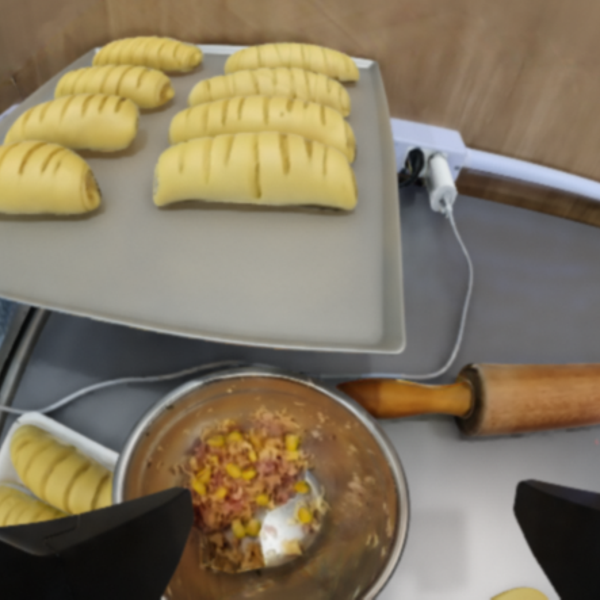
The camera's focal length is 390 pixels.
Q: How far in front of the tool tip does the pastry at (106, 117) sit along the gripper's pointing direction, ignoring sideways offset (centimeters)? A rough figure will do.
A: Something like 14 cm.
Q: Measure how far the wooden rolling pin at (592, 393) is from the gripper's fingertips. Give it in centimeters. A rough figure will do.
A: approx 30 cm
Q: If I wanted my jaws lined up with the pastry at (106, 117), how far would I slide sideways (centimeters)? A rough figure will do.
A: Just about 17 cm left.
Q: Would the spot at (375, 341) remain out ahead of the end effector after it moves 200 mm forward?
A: no
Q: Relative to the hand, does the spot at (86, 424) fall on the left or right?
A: Left for the spot at (86, 424).
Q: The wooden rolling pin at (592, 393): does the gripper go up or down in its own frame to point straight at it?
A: Move down.
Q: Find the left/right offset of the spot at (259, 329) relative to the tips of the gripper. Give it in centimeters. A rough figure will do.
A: It's 4 cm left.
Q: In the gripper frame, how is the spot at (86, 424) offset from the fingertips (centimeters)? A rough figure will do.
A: You'd move 21 cm left, 5 cm down and 18 cm forward.
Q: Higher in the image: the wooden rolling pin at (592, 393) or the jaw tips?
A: The wooden rolling pin at (592, 393) is higher in the image.
